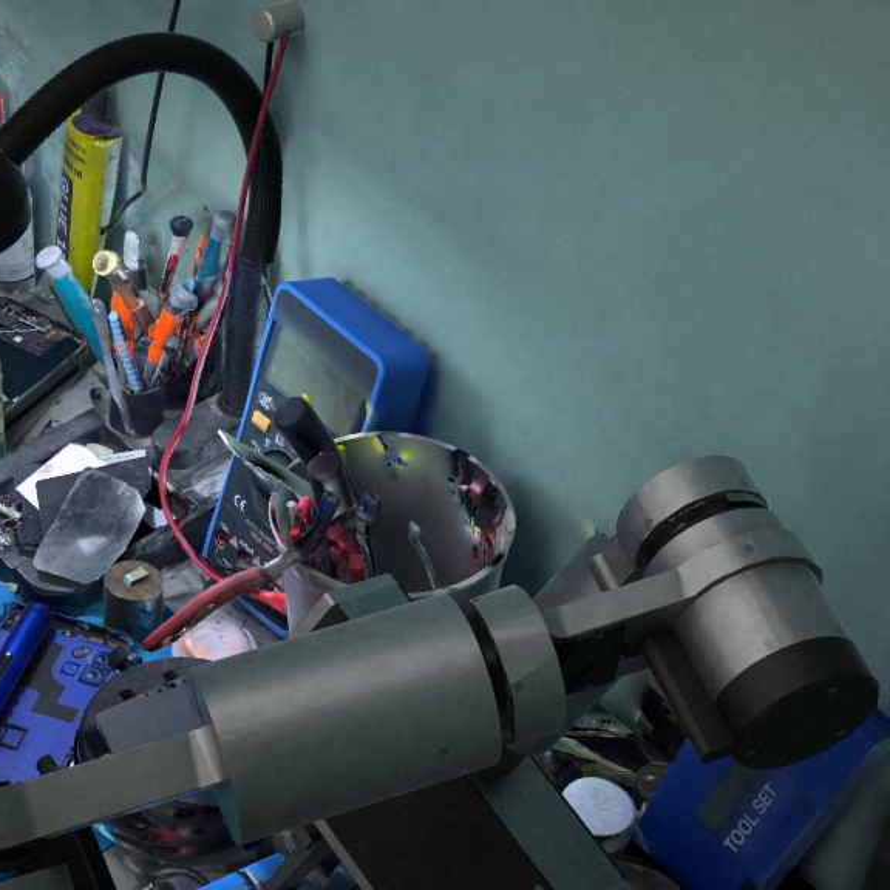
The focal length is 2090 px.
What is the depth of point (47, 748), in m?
1.077
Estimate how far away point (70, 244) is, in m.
1.282
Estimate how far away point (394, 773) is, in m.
0.671
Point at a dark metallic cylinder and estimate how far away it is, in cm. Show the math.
Position in the image: (122, 614)
Endpoints: (103, 601), (163, 601)
Apparent size = 163 − 103 = 60 px
True size ≈ 3.2 cm
Distance from the camera = focal length × true size ÷ apparent size = 2090 × 3.2 ÷ 60 = 111.5 cm
